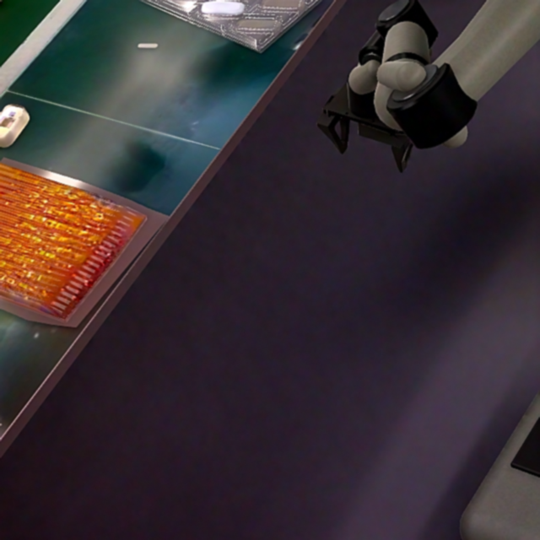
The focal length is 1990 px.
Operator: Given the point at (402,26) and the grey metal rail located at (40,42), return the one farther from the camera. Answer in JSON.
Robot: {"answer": "grey metal rail located at (40,42)"}
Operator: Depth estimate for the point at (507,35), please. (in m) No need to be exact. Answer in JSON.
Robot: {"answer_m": 2.3}
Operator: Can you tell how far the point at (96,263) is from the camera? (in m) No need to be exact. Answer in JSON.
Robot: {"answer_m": 2.8}
